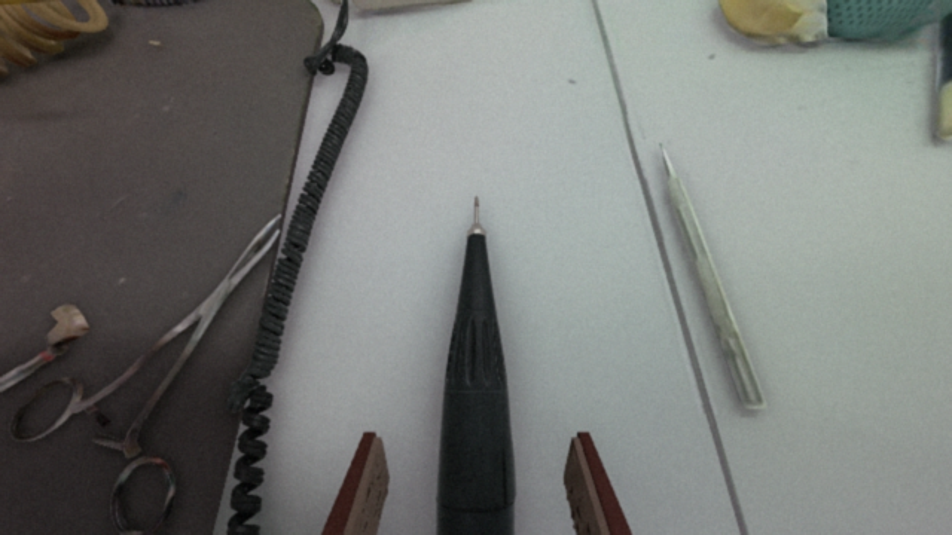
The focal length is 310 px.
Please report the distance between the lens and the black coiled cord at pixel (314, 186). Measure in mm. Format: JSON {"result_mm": 162}
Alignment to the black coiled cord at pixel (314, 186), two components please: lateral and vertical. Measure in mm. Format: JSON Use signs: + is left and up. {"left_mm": 85, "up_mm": 67}
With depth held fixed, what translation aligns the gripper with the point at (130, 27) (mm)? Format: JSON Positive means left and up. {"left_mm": 235, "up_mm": 154}
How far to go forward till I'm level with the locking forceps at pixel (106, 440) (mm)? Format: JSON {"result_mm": 18}
